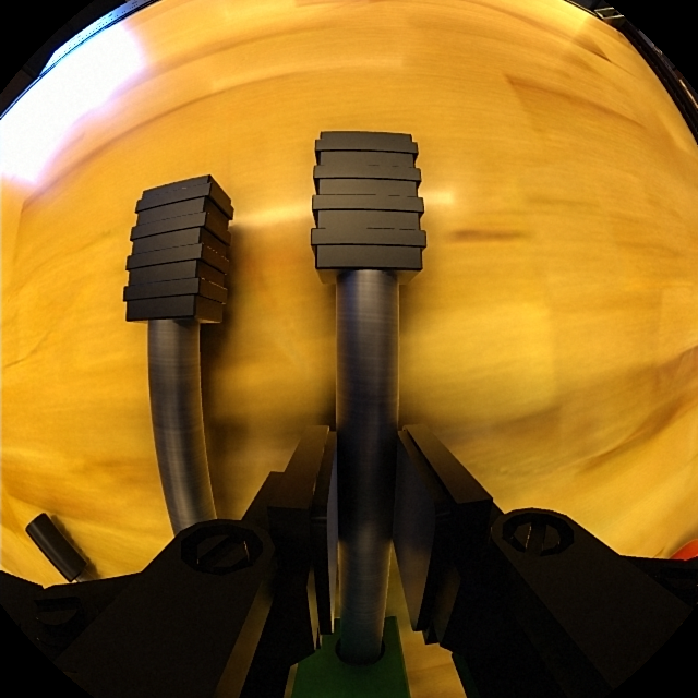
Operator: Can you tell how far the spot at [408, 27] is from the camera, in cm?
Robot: About 8.1 centimetres.
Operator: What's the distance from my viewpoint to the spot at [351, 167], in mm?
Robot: The camera is 57 millimetres from the spot at [351, 167].
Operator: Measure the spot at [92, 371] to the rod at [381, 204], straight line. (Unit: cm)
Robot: ~11.4 centimetres
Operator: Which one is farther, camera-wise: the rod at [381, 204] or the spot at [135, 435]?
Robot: It's the spot at [135, 435].
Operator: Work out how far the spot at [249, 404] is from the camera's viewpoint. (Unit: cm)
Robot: It's roughly 8.3 centimetres from the lens.
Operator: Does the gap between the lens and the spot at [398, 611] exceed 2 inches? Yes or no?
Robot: Yes.
